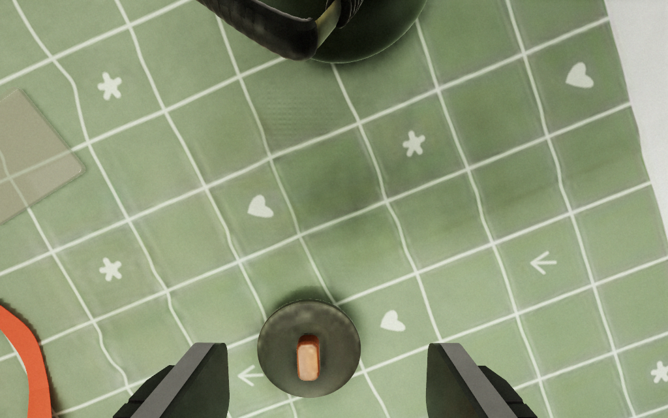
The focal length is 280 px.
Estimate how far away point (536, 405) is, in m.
0.178
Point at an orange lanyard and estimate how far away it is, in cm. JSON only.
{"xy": [40, 396], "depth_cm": 17.0}
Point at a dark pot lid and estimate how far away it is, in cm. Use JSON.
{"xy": [308, 358], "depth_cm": 14.7}
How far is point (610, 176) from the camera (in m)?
0.160
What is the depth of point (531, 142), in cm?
15.8
